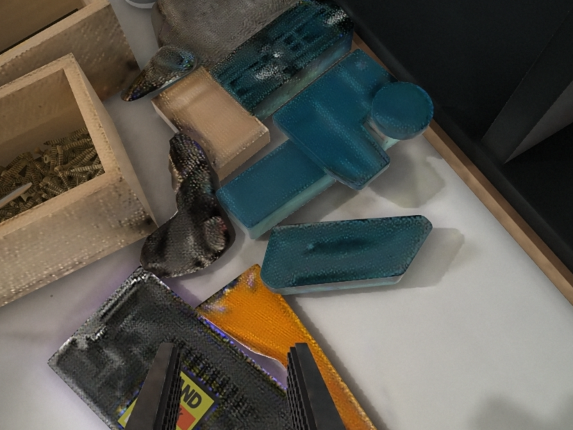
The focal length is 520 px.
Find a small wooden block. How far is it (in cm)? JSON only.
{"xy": [205, 112], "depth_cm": 38.0}
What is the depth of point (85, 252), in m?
0.352
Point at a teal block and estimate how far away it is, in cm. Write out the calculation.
Pixel: (364, 257)
Edges: (263, 261), (420, 248)
Size in pixels = √((420 − 263)² + (261 − 248)²) = 158 px
Real size ≈ 9.6 cm
Depth = focal length × real size / size in pixels = 520 × 9.6 / 158 = 31.6 cm
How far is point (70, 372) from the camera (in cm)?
33.0
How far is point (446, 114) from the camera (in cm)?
33.8
